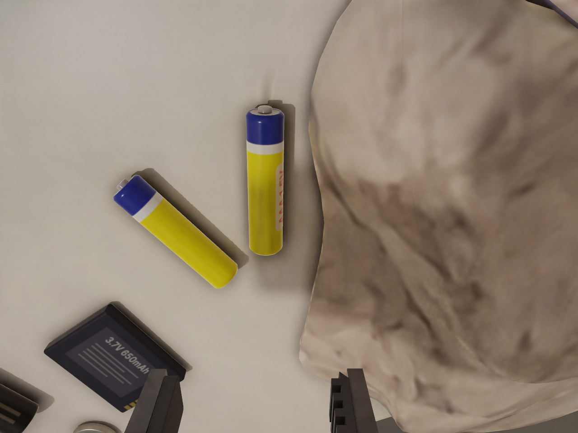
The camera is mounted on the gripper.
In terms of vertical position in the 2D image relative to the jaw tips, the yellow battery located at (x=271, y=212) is further up.
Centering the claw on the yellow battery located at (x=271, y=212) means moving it 0 centimeters right and 3 centimeters up.
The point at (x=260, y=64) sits 8 centimeters from the gripper's fingertips.
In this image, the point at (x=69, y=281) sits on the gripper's left.
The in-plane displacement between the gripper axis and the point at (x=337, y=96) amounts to 2 centimeters right and 6 centimeters up.
